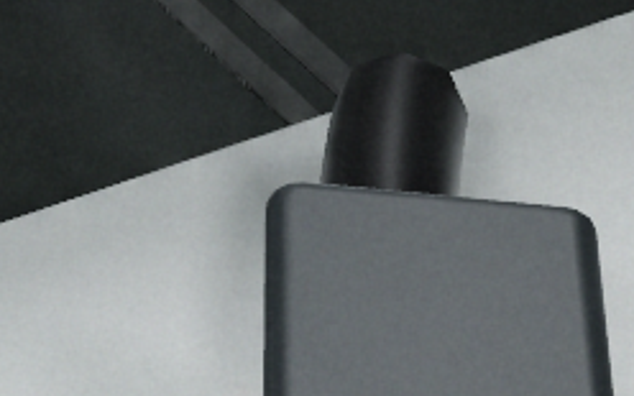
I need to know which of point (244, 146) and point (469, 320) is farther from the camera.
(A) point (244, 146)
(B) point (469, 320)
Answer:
A
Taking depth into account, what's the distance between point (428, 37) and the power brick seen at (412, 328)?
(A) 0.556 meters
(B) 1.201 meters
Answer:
B
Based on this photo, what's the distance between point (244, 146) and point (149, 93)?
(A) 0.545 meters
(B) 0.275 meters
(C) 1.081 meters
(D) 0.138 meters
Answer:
C
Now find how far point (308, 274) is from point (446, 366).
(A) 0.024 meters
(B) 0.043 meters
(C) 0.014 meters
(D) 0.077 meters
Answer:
A
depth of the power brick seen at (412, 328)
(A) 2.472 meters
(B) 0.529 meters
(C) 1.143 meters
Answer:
B
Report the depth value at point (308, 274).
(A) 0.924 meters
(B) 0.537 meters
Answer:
B
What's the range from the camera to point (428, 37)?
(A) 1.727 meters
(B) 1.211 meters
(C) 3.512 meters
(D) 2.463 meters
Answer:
A
